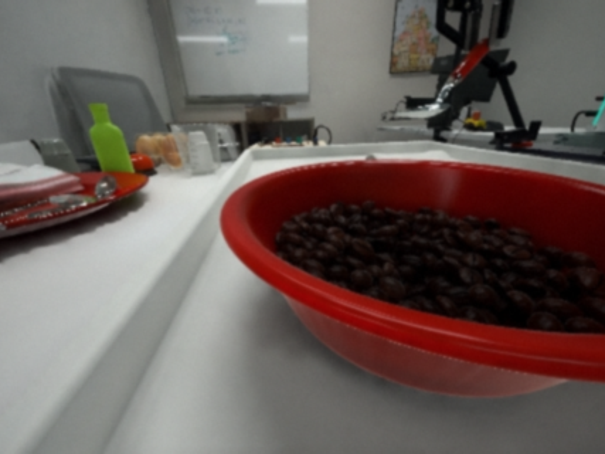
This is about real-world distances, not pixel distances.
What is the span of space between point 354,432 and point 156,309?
8.6 centimetres

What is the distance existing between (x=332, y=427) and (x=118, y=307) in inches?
3.26

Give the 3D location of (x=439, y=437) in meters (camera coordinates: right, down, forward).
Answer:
(0.039, 0.060, 0.069)

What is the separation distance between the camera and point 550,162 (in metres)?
0.324

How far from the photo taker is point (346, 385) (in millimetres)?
85

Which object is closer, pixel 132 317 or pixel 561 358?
pixel 561 358

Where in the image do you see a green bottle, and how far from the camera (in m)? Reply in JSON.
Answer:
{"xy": [112, 141], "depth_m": 0.389}

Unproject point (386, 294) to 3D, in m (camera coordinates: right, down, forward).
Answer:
(0.034, 0.027, 0.099)

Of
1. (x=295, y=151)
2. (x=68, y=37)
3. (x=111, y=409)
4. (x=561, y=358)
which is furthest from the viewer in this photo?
(x=68, y=37)

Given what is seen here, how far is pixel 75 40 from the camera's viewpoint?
136.6 cm

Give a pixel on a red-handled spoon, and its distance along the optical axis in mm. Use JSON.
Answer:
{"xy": [456, 75], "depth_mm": 251}

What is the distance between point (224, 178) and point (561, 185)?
27.6cm

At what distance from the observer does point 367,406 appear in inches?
3.08

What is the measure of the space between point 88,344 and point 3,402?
0.178ft

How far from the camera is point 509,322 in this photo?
0.080 m

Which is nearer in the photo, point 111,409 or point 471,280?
point 111,409

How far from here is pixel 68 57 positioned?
51.74 inches

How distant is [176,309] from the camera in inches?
4.61

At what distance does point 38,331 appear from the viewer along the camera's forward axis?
12.3 cm
